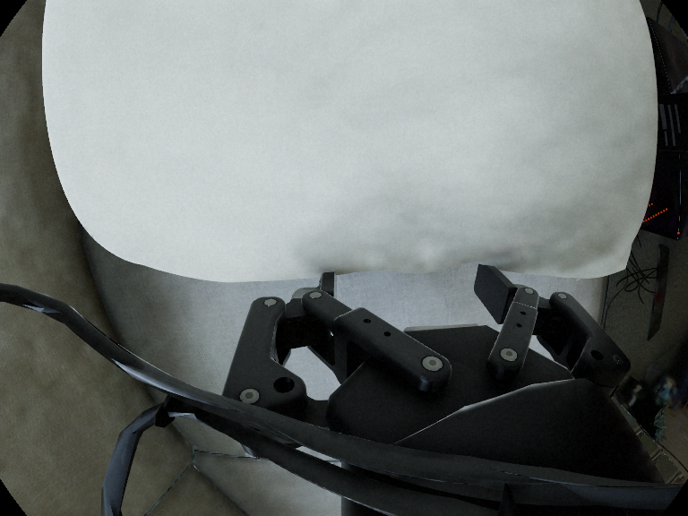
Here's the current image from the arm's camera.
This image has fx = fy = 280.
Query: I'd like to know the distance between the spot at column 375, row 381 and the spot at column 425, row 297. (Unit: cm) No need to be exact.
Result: 17 cm.
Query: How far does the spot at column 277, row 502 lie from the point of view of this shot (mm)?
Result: 369 mm.
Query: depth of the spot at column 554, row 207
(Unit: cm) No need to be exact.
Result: 10 cm.
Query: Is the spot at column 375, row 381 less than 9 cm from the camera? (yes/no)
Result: Yes.
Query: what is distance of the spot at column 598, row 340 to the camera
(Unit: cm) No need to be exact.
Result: 7 cm.
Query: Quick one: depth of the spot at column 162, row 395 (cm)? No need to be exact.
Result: 29 cm.
